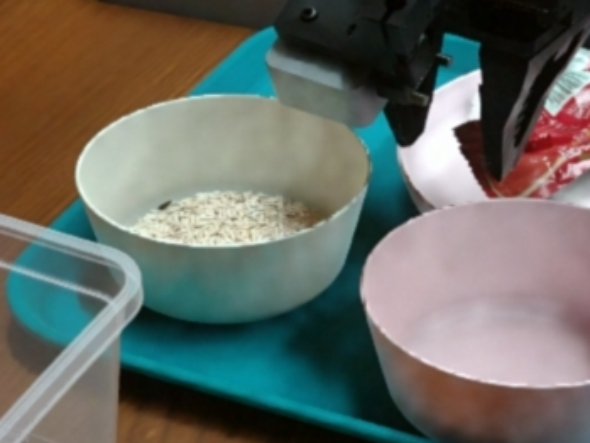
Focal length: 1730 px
the spot at <249, 127> camera range = 75.1 cm
distance the white rice at <147, 224> to the pale pink bowl at <535, 366> = 17.9 cm
range to the pale pink bowl at <535, 366> = 65.8 cm
the spot at <249, 127> / the spot at <511, 374> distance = 17.1 cm
the white rice at <147, 224> camera range = 73.3 cm
the spot at <161, 5> distance from viewpoint = 93.6 cm
sensor-to-spot at <359, 175> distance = 71.0 cm
